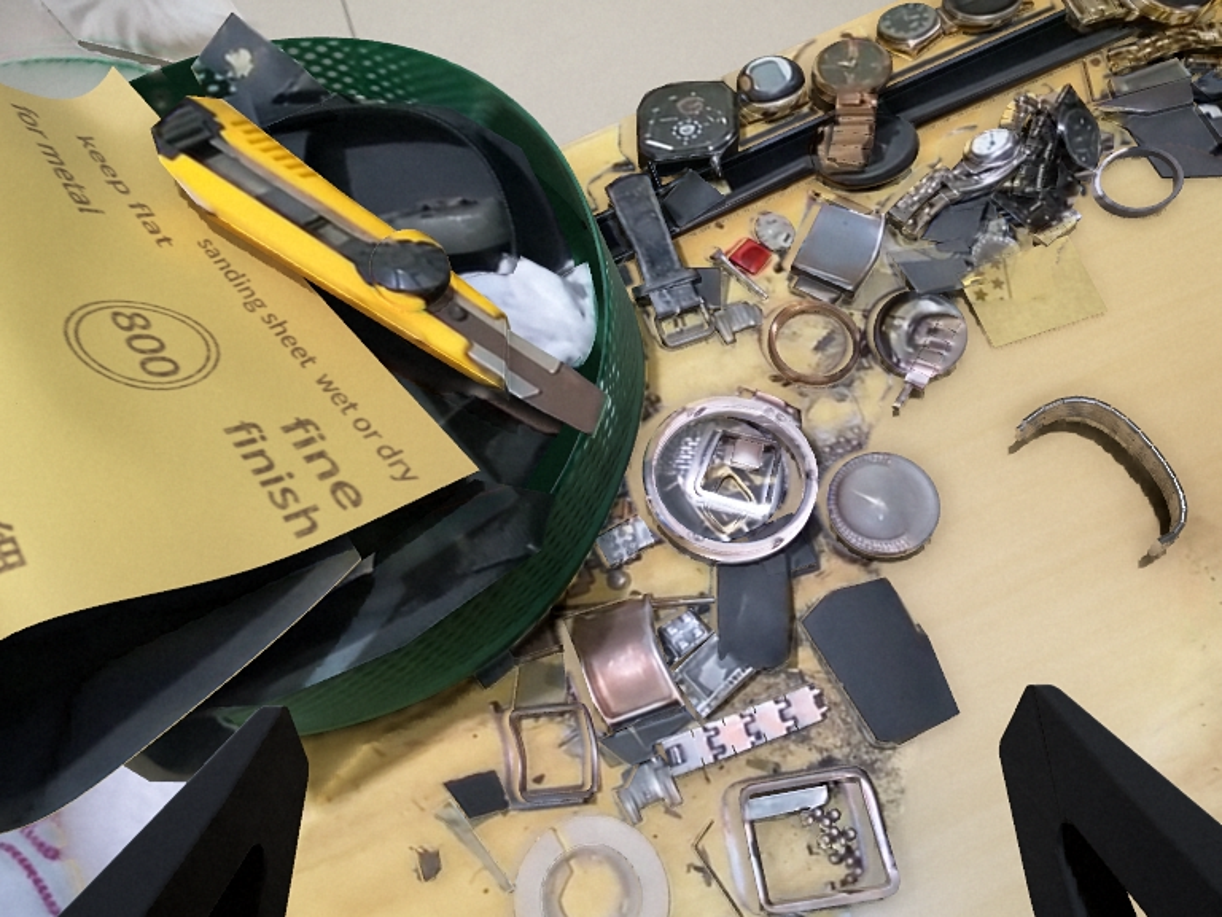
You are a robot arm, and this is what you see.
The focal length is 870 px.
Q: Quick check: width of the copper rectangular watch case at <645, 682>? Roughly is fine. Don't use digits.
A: Three centimetres
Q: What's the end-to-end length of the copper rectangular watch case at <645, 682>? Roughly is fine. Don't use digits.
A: Four centimetres
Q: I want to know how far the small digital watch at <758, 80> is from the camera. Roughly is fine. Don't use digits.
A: Thirty-eight centimetres
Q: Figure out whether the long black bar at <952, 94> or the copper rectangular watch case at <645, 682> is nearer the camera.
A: The copper rectangular watch case
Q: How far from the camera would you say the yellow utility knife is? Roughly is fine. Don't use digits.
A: Twenty-nine centimetres
